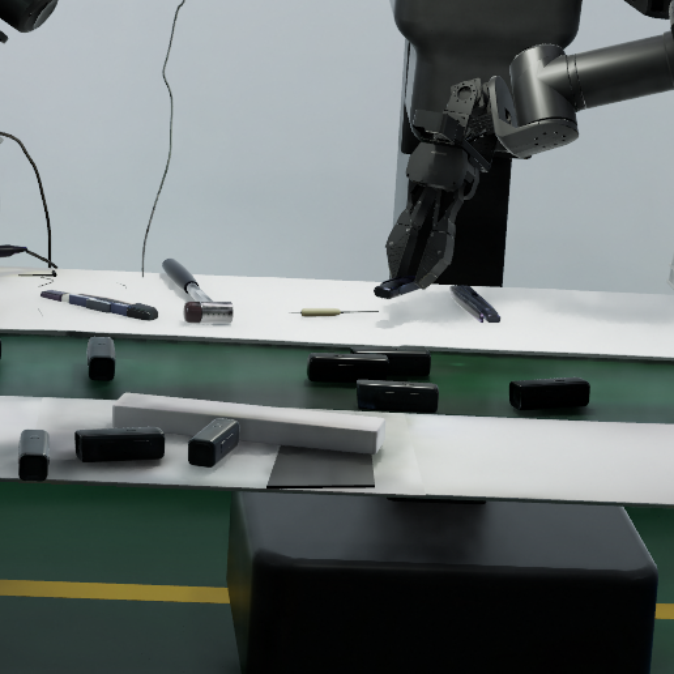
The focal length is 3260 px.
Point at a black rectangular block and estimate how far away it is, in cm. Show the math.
Location: (580, 388)
Endpoints: (509, 396), (590, 391)
Size in the image = sqrt((590 - 509)**2 + (396 - 391)**2) = 81 px
Real size ~ 9.7 cm
Depth = focal length * real size / size in the image = 3260 * 9.7 / 81 = 390.4 cm
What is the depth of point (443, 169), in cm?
425.2
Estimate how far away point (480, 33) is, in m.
4.489
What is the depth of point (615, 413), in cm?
388.4
